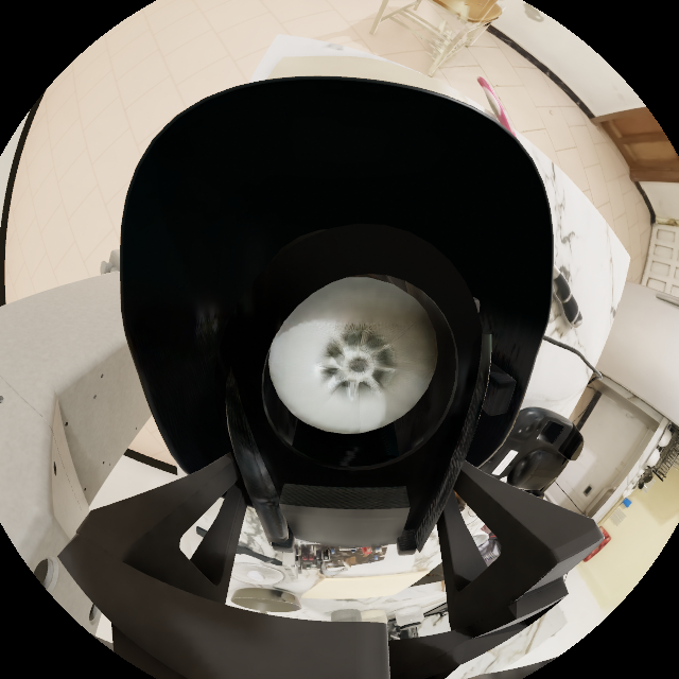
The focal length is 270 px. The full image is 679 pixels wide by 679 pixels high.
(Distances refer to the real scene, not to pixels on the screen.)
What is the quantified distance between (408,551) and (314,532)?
42 mm

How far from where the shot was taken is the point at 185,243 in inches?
4.55

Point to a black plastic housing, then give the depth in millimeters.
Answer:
(307, 494), 83 millimeters

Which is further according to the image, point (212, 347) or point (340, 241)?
point (212, 347)

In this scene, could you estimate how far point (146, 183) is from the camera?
6.8cm

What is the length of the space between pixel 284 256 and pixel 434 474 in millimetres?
87

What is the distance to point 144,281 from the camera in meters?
0.087

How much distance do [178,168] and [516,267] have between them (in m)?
0.164

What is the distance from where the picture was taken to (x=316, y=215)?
0.195 meters

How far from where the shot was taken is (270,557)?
15.29 inches

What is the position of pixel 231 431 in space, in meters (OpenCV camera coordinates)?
(-0.035, 0.030, 0.078)

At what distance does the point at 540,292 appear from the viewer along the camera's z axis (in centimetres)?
9.7

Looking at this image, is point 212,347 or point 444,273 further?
point 212,347

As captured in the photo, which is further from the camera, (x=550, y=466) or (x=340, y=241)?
(x=550, y=466)

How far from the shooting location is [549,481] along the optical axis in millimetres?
281

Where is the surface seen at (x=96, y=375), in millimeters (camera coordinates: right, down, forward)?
(-214, 31, 162)

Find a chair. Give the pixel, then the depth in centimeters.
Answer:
(430,70), 82.4 centimeters

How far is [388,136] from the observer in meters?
0.102

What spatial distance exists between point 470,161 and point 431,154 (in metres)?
0.022
